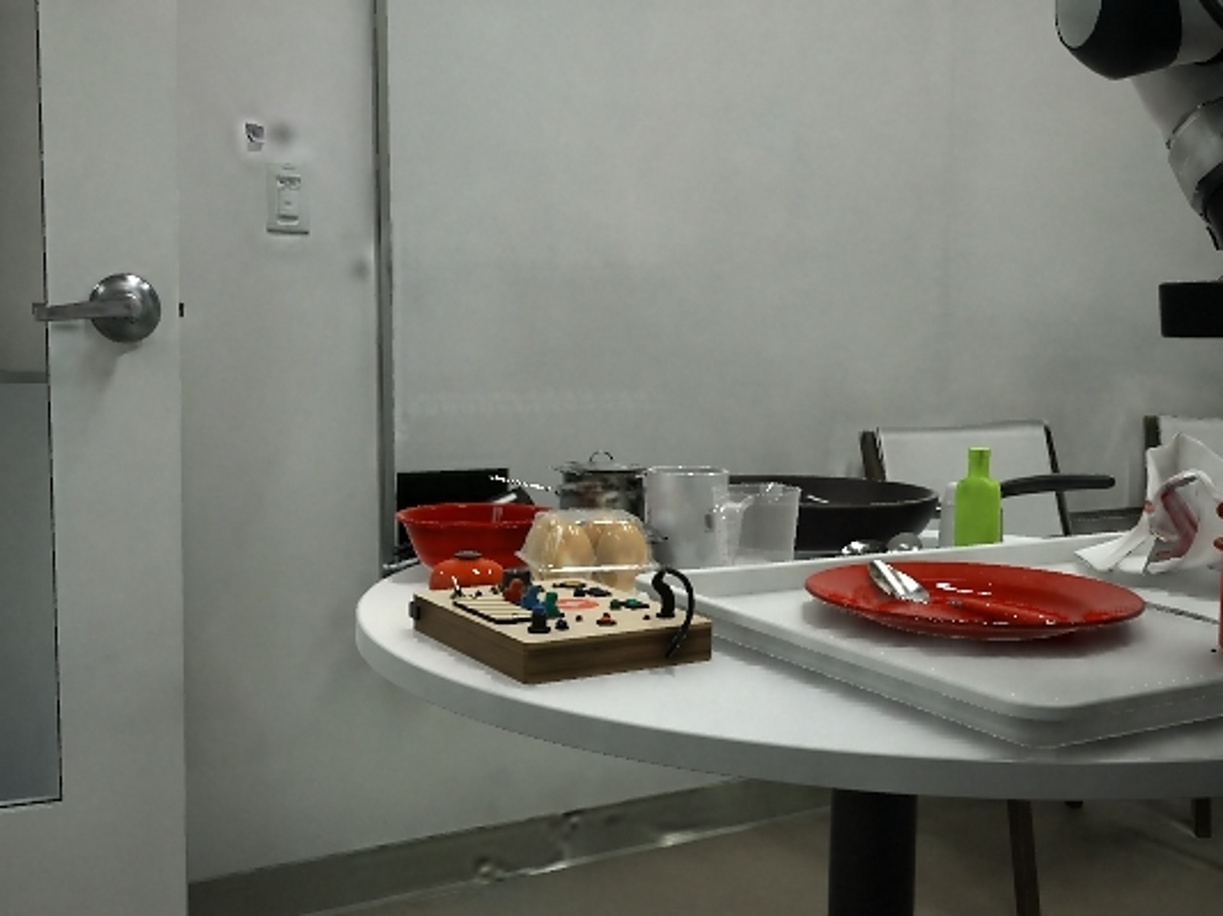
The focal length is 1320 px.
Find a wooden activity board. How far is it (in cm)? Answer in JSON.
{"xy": [528, 646], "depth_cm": 85.7}
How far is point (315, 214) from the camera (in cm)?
210.2
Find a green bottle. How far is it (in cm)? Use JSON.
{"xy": [978, 487], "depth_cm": 132.3}
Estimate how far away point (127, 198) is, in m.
1.75
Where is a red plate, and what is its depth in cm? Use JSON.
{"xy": [985, 586], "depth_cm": 113.5}
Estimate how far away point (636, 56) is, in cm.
233.9
